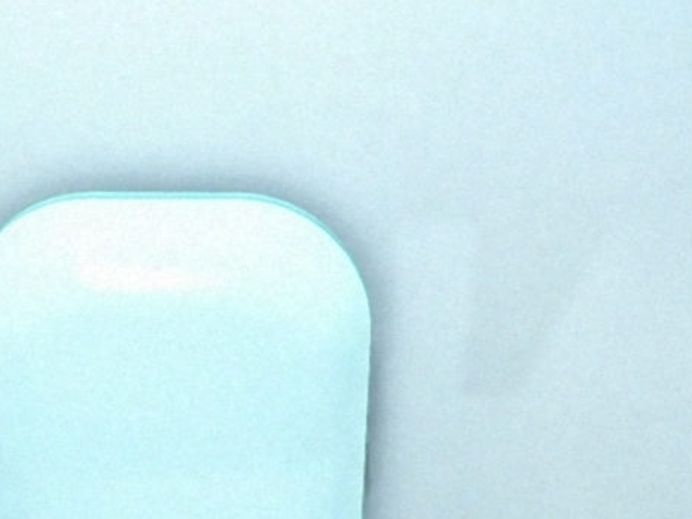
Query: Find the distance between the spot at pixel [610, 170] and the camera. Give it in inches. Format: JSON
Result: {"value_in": 4.9}
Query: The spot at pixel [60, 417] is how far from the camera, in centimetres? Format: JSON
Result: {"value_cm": 10.0}
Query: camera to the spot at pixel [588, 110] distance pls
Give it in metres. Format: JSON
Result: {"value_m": 0.124}
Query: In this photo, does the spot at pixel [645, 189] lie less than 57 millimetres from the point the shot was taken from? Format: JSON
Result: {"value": false}
